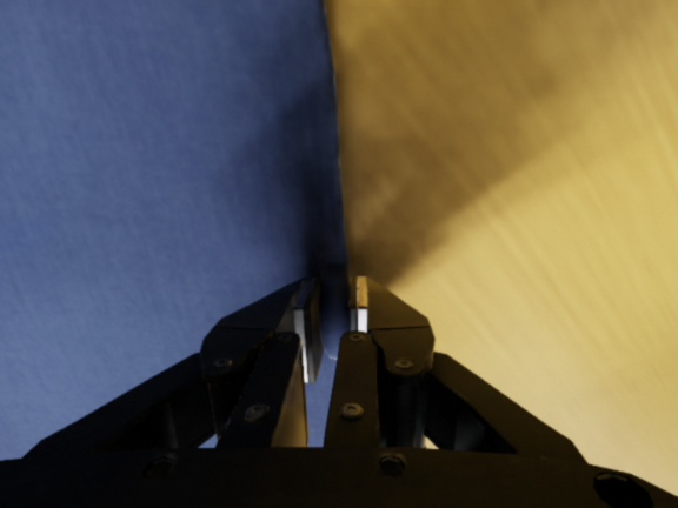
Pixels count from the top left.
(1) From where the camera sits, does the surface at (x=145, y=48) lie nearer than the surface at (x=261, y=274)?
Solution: Yes
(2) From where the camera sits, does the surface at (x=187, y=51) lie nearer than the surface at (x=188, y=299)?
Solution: Yes
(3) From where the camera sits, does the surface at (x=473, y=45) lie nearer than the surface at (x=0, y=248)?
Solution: Yes
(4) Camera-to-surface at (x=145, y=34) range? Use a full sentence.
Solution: The estimated depth of the surface at (x=145, y=34) from the camera is 11.3 centimeters.
